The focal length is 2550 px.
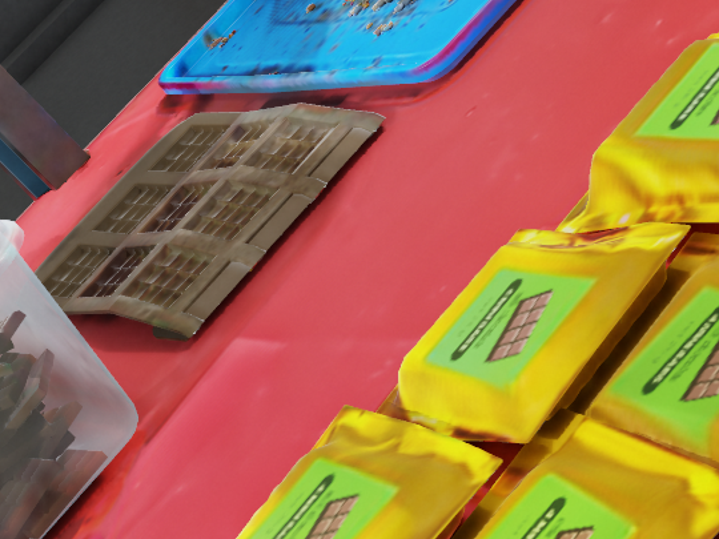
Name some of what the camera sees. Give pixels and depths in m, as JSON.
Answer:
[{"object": "blue tray", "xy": [254, 51], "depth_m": 1.069}, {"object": "brown chocolate mold", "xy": [223, 217], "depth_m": 0.936}]

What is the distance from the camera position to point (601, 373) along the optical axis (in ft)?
2.229

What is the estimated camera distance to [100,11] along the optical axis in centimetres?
140.7

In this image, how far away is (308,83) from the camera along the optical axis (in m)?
0.982

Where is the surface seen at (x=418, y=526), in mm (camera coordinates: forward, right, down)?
(654, 15, 66)

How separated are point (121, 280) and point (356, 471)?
28.7 centimetres

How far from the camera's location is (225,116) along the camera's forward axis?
1022 millimetres

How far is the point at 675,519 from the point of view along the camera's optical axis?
1.934ft

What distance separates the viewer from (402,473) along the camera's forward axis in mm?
674

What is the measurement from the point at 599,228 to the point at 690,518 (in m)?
0.165

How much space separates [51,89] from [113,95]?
8.9 cm

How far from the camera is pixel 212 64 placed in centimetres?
109.2

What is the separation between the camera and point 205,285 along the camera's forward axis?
0.897 m

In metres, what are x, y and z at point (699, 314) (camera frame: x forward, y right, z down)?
(0.655, 0.088, 0.012)
